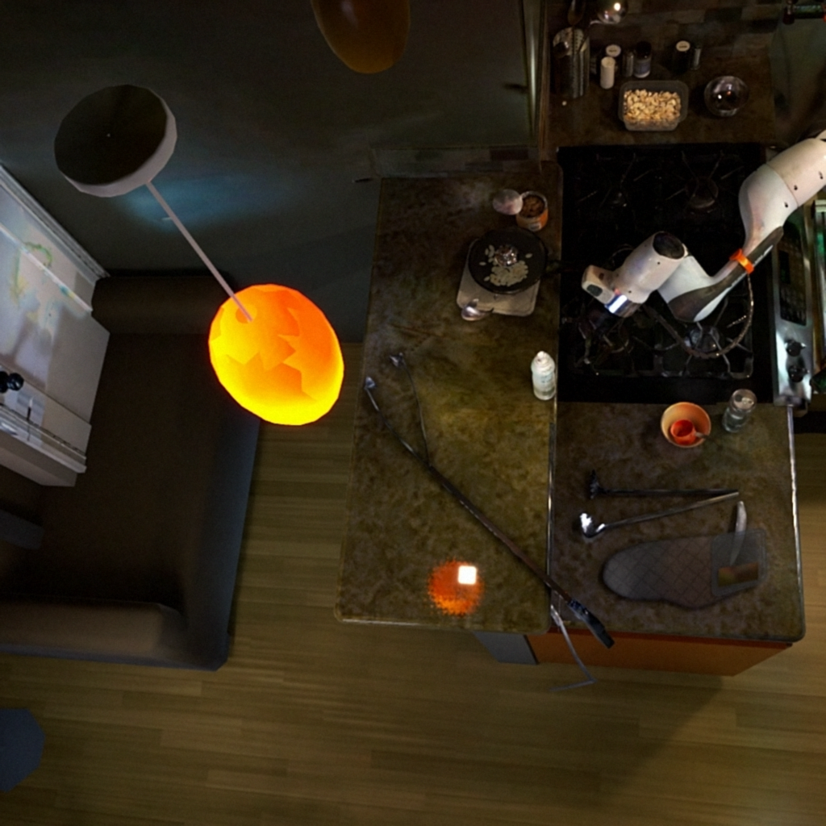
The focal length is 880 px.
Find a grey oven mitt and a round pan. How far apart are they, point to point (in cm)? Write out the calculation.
Grey oven mitt: pixel (653, 561), depth ≈ 206.5 cm
Round pan: pixel (502, 276), depth ≈ 218.1 cm
Difference across the image ≈ 76.7 cm
Depth difference = 218.1 - 206.5 = 11.6 cm
Straight-line distance = sqrt(difference across the image^2 + depth difference^2) = sqrt(76.7^2 + 11.6^2) = 77.6 cm
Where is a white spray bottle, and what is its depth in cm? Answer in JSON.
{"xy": [545, 379], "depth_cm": 199.8}
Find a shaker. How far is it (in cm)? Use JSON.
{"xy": [739, 401], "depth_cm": 204.8}
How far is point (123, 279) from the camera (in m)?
3.046
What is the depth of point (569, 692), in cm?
288.8
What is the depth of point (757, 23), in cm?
245.3
